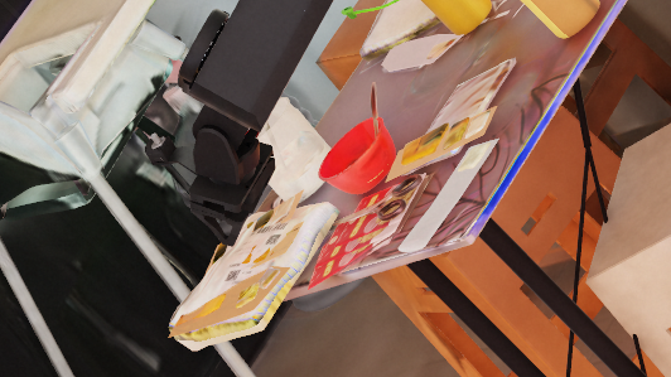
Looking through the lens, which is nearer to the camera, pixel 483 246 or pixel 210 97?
pixel 210 97

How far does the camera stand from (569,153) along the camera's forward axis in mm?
4335

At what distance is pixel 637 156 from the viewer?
13.327ft

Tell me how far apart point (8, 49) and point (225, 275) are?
1.844 meters

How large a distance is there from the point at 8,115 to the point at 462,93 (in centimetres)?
154.8

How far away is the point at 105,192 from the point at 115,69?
23.8 centimetres

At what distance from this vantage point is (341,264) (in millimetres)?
3709

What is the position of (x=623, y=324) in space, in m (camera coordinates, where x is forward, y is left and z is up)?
(3.927, -0.358, -0.169)

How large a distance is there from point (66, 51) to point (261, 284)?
1.798m

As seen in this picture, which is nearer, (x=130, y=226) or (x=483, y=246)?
(x=483, y=246)

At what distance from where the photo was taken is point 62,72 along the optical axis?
527.7cm

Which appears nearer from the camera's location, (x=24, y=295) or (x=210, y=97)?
(x=210, y=97)

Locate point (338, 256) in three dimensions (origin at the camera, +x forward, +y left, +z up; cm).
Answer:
(372.9, -0.4, -8.0)

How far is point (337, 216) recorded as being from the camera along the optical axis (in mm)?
3842

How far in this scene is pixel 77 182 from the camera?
207.42 inches

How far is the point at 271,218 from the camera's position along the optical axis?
388.4 cm

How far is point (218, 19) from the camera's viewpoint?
3261 mm
